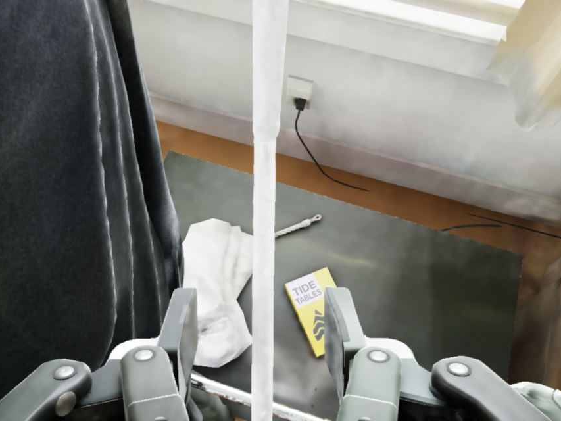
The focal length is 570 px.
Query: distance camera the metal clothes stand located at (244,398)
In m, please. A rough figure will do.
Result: 0.8 m.
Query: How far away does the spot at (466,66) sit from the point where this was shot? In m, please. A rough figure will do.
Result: 1.3 m.
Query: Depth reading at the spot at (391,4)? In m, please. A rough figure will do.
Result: 1.2 m.
